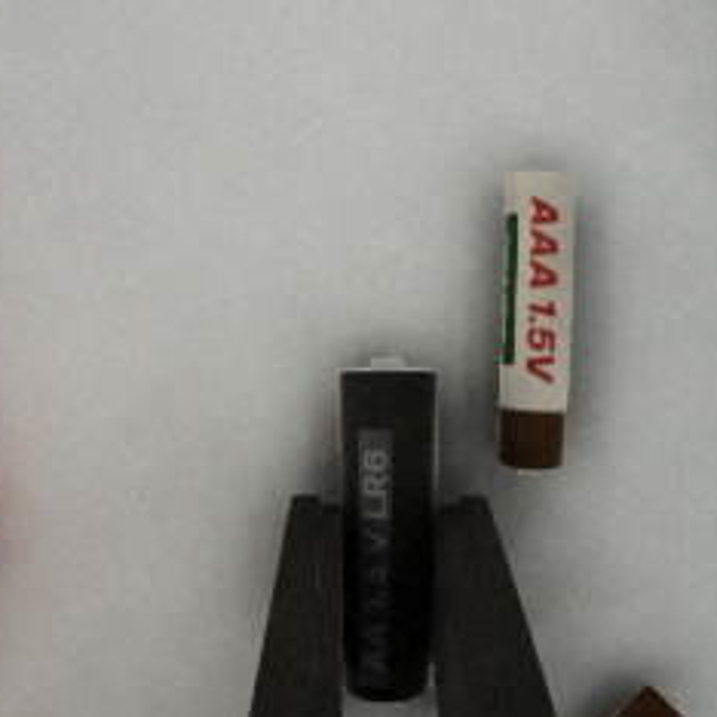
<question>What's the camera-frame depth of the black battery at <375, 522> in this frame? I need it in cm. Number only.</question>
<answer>10.7</answer>
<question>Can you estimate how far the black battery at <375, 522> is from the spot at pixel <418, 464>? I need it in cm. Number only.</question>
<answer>1.0</answer>
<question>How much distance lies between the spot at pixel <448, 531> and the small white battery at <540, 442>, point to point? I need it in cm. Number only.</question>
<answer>1.9</answer>
